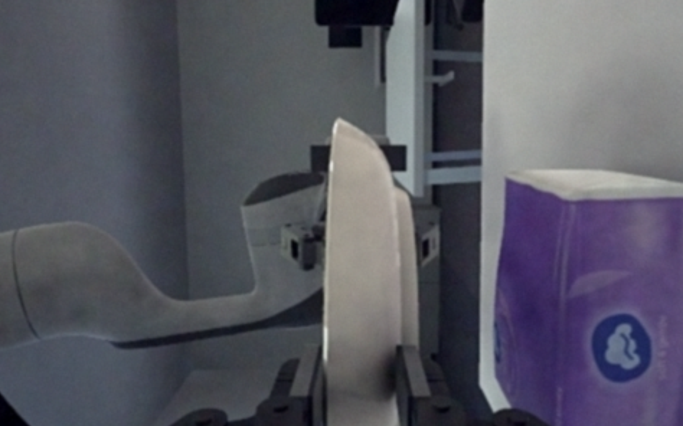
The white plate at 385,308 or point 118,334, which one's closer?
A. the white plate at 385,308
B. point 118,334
A

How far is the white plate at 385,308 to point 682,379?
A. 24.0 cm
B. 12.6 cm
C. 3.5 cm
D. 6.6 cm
B

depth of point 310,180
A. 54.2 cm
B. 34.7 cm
A

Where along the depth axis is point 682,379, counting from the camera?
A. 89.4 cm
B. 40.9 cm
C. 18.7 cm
C

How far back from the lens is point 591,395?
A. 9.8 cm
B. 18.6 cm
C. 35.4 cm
B

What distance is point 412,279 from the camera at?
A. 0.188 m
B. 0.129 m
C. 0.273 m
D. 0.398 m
A

